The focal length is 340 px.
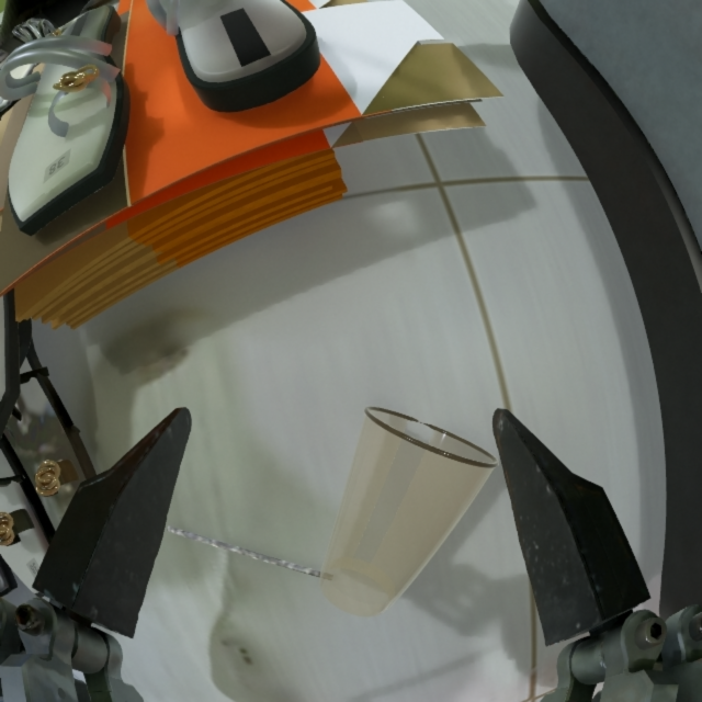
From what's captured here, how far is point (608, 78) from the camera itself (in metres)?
0.09

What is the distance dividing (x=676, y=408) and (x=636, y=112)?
13.6 centimetres

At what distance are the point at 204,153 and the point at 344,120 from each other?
0.199 feet

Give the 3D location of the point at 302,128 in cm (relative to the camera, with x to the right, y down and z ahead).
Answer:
(-2.0, -9.2, 12.2)

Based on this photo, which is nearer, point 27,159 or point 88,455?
point 27,159

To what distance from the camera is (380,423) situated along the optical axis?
130 mm

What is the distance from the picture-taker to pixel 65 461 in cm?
15.5

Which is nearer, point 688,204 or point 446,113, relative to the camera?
point 688,204

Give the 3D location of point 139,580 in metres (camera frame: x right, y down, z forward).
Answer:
(-0.044, 0.048, 0.051)

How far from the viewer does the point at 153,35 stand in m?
0.13

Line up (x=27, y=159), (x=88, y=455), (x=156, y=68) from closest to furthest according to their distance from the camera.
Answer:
(x=27, y=159) < (x=156, y=68) < (x=88, y=455)

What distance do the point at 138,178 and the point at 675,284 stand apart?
23.6cm

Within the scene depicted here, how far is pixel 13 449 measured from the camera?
6.26 inches

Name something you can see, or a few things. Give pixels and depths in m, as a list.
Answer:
- translucent drinking cup (395,482): 0.122 m
- thin silver strip (317,572): 0.165 m

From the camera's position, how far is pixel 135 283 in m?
0.17

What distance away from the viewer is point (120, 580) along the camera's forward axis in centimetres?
4.5

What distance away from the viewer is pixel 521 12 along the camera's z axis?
0.12m

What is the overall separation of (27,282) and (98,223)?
77 millimetres
